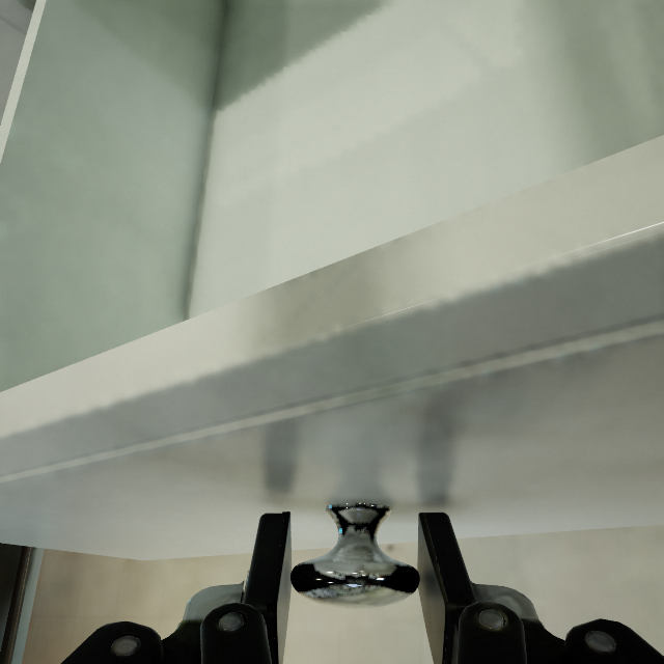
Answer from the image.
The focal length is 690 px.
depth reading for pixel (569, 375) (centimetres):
8.6
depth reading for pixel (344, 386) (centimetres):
9.7
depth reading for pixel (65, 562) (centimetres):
164.5
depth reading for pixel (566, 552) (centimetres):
90.4
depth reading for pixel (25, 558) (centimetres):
175.3
